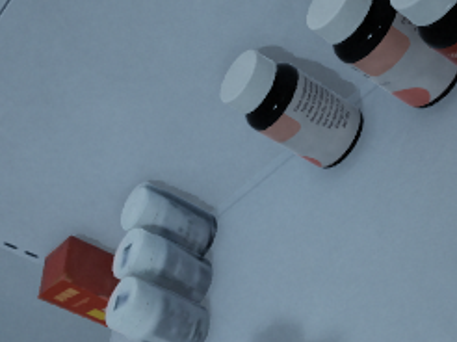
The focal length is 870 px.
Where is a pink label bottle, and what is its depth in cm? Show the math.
Location: (301, 108)
Opposite edges: (288, 150), (326, 85)
Apparent span = sqrt((326 - 288)^2 + (150 - 85)^2) = 75 px
Physical span: about 5.9 cm
Depth = focal length * physical span / apparent span = 870 * 5.9 / 75 = 68.4 cm
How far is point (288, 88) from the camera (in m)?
0.672
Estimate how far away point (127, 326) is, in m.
0.755
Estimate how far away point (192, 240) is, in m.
0.837
